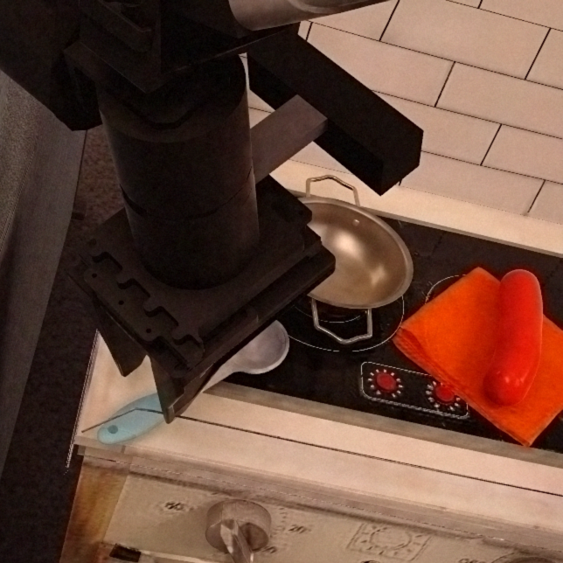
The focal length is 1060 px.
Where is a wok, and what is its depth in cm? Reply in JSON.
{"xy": [356, 288], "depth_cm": 68.6}
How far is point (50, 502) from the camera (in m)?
1.278
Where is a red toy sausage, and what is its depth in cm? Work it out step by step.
Position in the image: (513, 331)
Edges: (497, 335), (540, 342)
Apparent size = sqrt((540 - 497)**2 + (342 - 335)**2) = 44 px
Actual size ~ 2.6 cm
Distance = focal length * actual size / apparent size = 1060 * 2.6 / 44 = 62.6 cm
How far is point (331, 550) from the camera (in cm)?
64.9
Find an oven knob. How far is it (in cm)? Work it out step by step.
Position in the image: (251, 530)
Edges: (209, 508), (264, 547)
Apparent size = sqrt((264 - 209)**2 + (547 - 508)**2) = 67 px
Actual size ~ 4.0 cm
Distance = focal length * actual size / apparent size = 1060 * 4.0 / 67 = 63.3 cm
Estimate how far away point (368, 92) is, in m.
0.481
